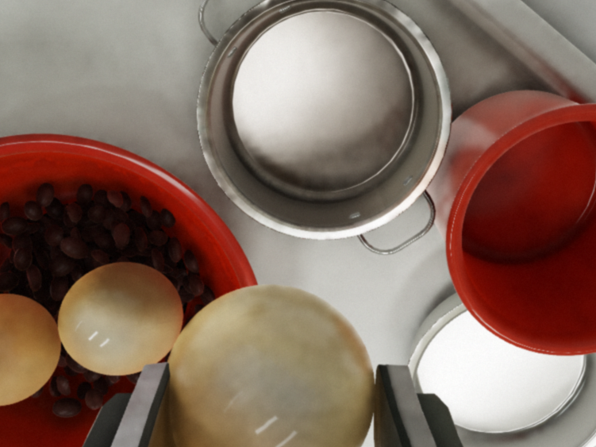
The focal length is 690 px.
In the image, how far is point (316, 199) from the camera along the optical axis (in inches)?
12.37

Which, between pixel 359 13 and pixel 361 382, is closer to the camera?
pixel 361 382

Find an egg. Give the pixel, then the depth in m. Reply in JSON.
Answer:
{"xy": [110, 335], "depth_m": 0.250}

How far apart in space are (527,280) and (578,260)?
24mm

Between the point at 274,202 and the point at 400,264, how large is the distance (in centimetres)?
7.1

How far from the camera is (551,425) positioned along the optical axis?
1.135 ft

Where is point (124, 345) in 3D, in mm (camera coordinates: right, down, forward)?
(-64, 45, 254)

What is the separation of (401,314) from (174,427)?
21.3cm

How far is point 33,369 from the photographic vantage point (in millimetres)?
269

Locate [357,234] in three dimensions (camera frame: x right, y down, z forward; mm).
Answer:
(24, 5, 281)

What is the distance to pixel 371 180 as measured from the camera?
0.312 metres

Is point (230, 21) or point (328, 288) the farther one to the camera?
point (328, 288)

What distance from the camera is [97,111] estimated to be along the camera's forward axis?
307 millimetres

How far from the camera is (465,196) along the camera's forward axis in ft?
0.759

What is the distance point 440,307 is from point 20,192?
0.197 metres

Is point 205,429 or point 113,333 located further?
point 113,333

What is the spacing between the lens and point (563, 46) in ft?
0.884

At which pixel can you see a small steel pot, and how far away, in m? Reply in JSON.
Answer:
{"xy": [299, 75], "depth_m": 0.299}

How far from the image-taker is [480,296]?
24.9 cm
